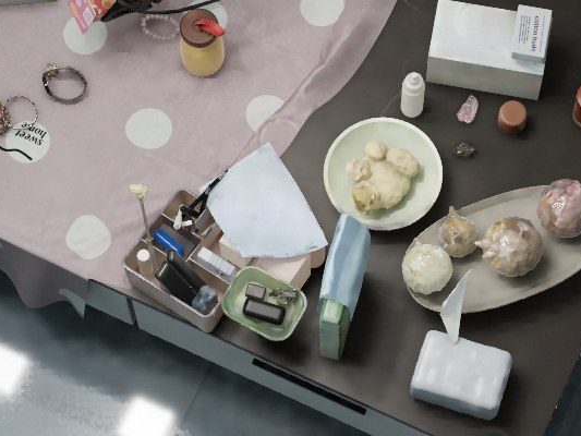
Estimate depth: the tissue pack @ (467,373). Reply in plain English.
The camera sees the tissue pack @ (467,373) at a depth of 4.15 metres.
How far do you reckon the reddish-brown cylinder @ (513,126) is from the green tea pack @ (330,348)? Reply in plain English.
Measured point to point, the reddish-brown cylinder @ (513,126) and the green tea pack @ (330,348) are 0.47 metres apart.
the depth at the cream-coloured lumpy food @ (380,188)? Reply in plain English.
The picture puts the cream-coloured lumpy food @ (380,188) at a depth of 4.27 metres.
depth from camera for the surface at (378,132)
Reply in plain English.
From the viewpoint of this photo, the surface at (378,132) is 4.32 metres away.
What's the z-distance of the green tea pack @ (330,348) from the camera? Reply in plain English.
From the viewpoint of this photo, the green tea pack @ (330,348) is 4.18 metres away.
